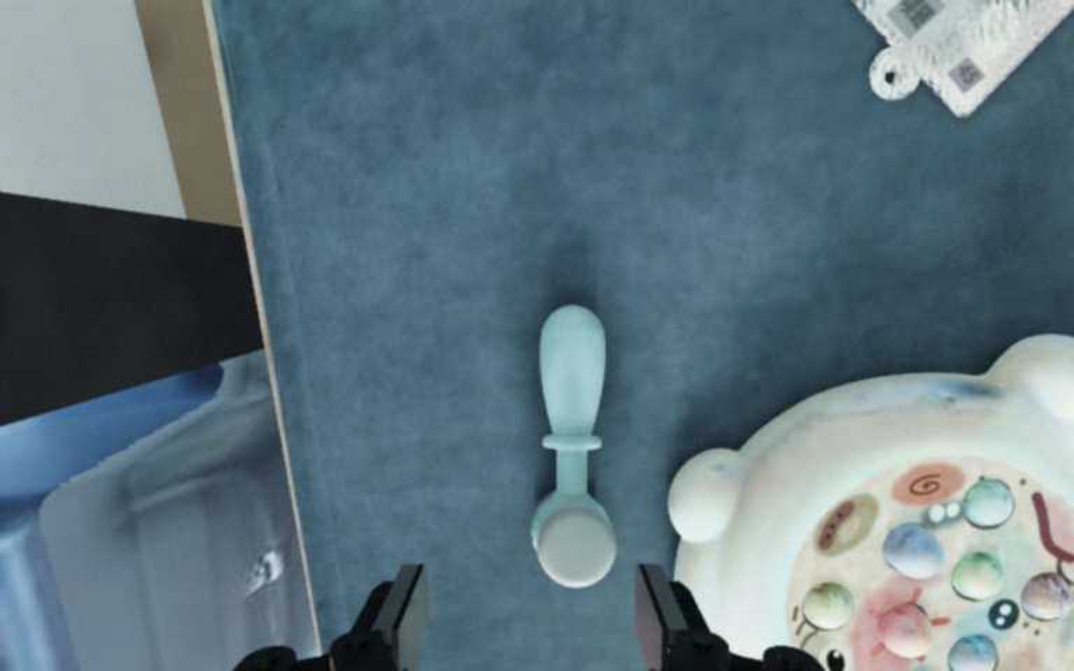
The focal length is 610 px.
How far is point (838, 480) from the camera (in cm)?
27.9
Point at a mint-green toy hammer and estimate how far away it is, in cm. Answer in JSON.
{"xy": [564, 530], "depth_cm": 25.8}
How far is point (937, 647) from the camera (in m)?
0.288
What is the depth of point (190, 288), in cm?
57.1
